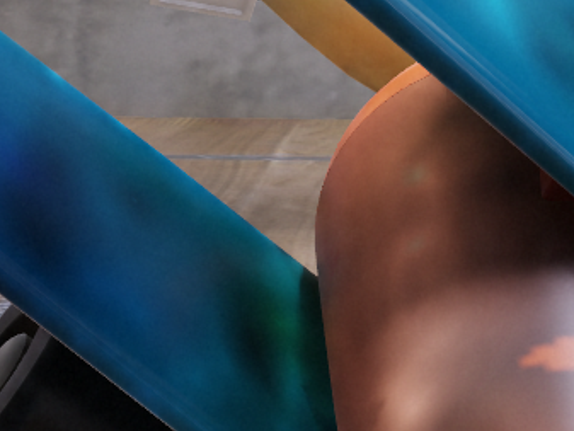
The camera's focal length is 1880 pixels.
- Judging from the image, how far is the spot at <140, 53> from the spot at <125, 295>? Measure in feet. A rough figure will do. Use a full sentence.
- The Euclidean distance from the spot at <140, 53> to the spot at <125, 295> measures 4 ft.
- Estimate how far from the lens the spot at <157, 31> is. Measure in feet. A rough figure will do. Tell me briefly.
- The spot at <157, 31> is at a depth of 5 ft.
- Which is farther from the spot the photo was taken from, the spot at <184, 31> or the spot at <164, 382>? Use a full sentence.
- For the spot at <184, 31> versus the spot at <164, 382>, the deeper object is the spot at <184, 31>.
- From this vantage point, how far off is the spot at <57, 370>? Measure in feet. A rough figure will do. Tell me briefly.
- The depth of the spot at <57, 370> is 1 ft.
